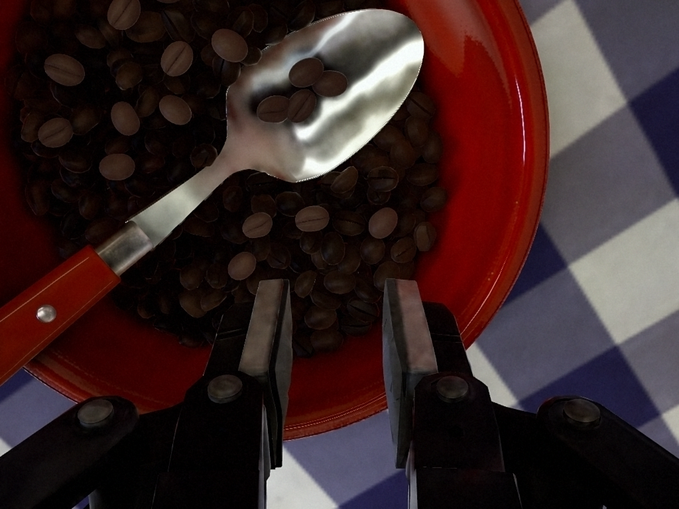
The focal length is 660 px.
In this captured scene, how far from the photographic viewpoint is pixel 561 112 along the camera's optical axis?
8.53 inches

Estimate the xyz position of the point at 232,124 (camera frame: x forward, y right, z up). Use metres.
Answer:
(0.194, -0.032, 0.038)

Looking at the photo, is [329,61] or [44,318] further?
[329,61]

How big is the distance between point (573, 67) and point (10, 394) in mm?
234

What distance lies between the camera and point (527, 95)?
6.20 inches

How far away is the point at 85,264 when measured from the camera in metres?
0.176

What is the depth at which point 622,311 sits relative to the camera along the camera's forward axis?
24.5cm

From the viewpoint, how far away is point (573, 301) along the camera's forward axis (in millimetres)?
243

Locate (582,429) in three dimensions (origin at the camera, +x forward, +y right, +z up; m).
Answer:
(0.096, 0.035, -0.026)

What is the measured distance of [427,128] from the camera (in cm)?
19.9

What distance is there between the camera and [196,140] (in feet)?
0.634

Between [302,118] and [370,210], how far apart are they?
0.112 feet

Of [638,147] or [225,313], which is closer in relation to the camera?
[225,313]

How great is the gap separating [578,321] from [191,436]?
18.8cm

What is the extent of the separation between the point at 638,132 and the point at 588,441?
158 mm

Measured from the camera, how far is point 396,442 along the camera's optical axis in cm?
12.2

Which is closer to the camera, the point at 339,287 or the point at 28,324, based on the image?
the point at 28,324

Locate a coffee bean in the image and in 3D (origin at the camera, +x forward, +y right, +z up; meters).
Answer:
[243, 270], at (0.194, -0.028, -0.005)
